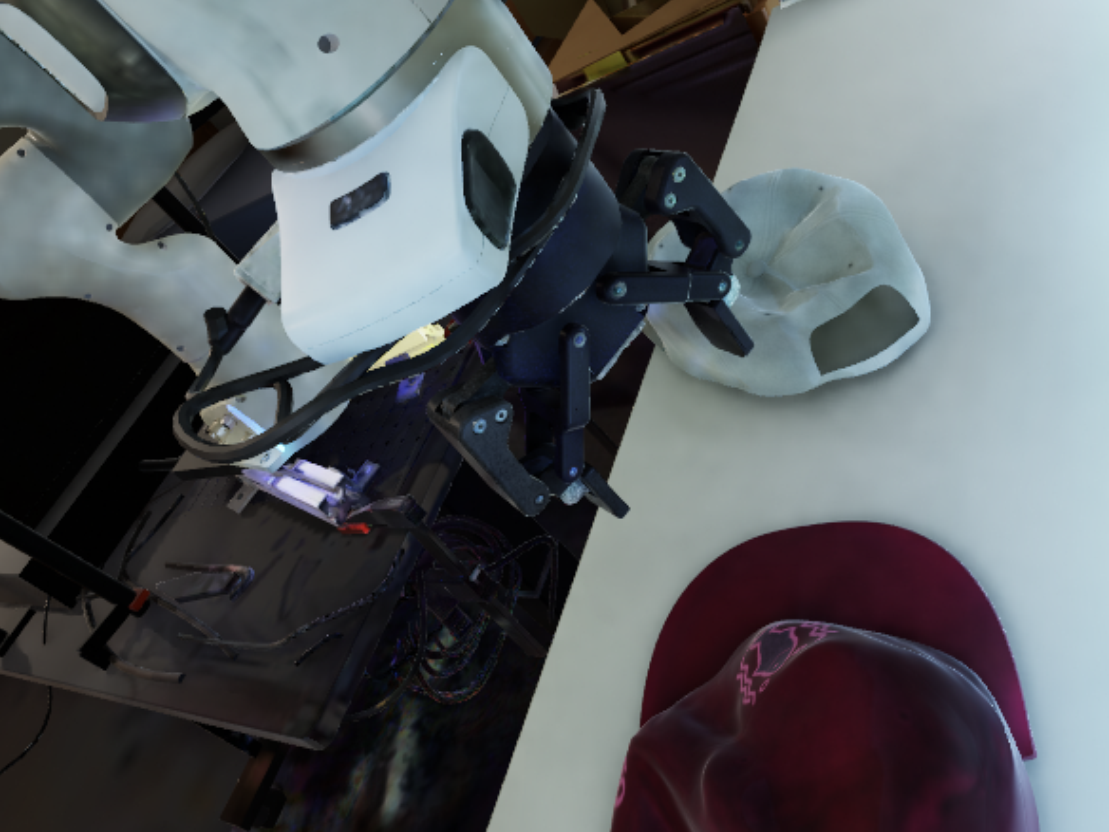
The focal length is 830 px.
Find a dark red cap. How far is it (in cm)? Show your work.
Location: (834, 669)
Endpoints: (613, 809), (1036, 809)
Span in pixels = 1036 - 613 = 423 px
Real span: about 18.4 cm
Distance from the camera = focal length * real span / span in pixels = 830 * 18.4 / 423 = 36.1 cm
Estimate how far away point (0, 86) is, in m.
0.654
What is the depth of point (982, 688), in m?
0.364
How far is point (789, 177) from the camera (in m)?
0.610
